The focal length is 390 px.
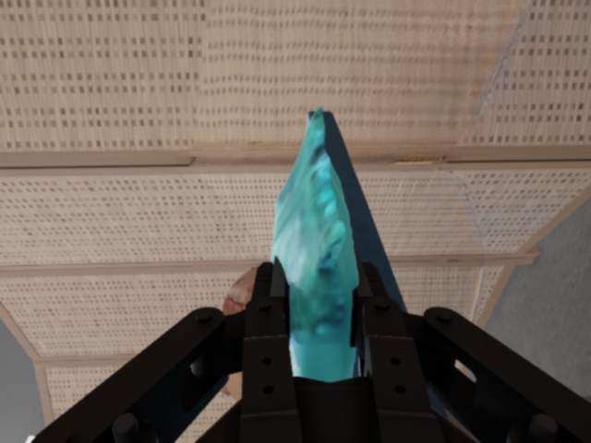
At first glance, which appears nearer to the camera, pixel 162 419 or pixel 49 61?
pixel 162 419

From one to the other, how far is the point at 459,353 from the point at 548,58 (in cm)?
85.9

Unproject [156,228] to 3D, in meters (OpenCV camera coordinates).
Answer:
(-0.352, 0.018, 1.001)

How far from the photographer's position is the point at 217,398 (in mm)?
1547

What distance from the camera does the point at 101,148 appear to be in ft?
2.548

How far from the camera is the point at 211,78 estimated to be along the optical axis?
2.460ft

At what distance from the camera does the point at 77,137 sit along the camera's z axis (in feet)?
2.525

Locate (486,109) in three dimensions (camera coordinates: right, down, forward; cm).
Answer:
(37.7, -22.2, 78.1)

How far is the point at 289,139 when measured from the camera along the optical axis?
0.784 metres

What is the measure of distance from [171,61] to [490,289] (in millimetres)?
1176

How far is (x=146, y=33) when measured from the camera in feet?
2.381

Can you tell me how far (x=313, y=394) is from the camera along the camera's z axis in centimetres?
9.6

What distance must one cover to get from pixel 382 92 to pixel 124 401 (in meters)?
0.764

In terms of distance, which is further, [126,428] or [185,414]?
[185,414]

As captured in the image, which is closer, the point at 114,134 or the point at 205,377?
the point at 205,377

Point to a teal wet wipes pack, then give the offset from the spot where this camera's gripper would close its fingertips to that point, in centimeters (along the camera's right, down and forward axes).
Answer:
(305,206), offset (-0.5, -3.0, -1.5)

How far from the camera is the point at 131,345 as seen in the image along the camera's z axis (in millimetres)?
1440

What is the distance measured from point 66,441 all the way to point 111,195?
0.874 meters
